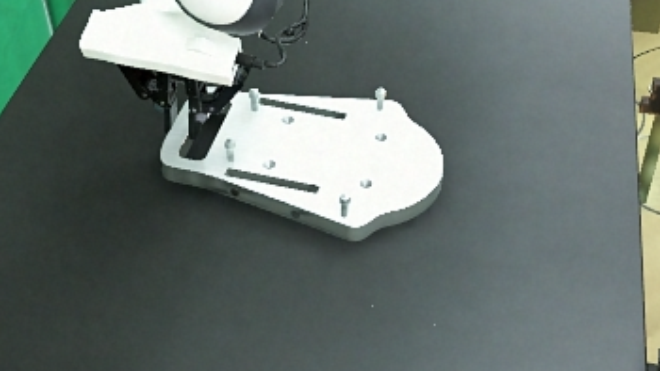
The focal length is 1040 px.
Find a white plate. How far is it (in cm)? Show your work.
Position in the image: (332, 191)
Endpoints: (160, 164), (442, 164)
Apparent span = 442 − 160 = 282 px
Real span ≈ 28.0 cm
Distance from the camera = focal length × real span / apparent span = 1040 × 28.0 / 282 = 103.3 cm
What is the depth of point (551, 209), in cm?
103.2
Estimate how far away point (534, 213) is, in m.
1.028
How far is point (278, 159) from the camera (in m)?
1.041
